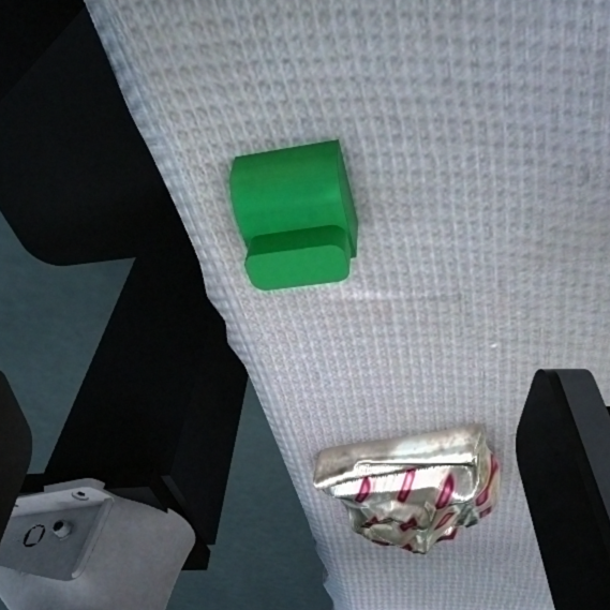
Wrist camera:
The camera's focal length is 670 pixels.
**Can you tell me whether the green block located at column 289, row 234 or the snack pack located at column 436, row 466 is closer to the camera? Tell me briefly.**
It's the green block.

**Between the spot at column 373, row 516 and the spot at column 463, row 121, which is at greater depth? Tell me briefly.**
The spot at column 373, row 516 is further away.

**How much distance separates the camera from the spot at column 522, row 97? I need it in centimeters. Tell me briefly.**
Looks like 35.2 centimetres.

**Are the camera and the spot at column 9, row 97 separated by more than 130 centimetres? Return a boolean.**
False

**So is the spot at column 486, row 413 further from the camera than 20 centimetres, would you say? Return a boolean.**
True

